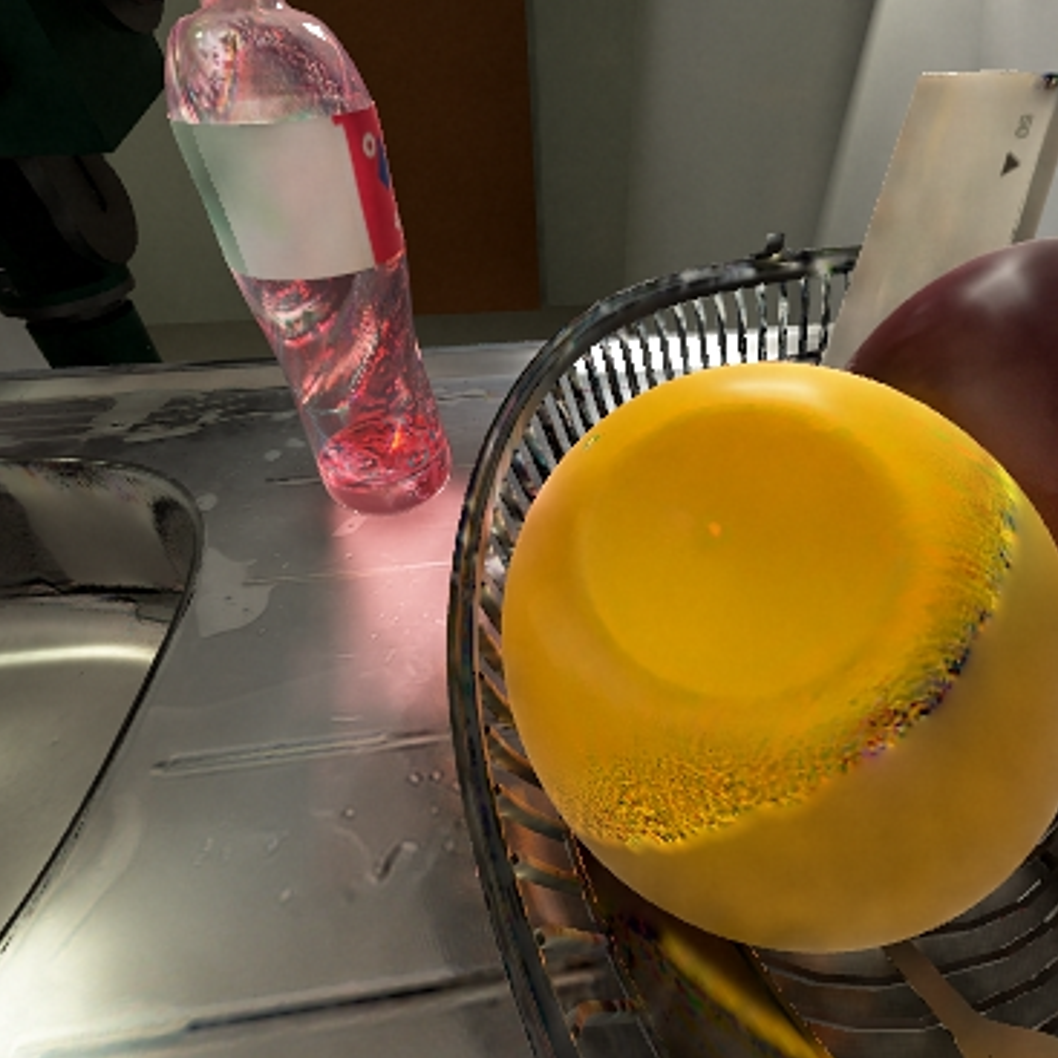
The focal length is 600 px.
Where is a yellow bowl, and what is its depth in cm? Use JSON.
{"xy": [880, 687], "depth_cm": 9.4}
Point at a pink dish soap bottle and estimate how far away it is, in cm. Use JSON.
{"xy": [249, 134], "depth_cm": 17.5}
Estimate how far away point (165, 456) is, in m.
0.331
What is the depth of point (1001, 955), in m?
0.154
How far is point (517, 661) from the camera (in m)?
0.131
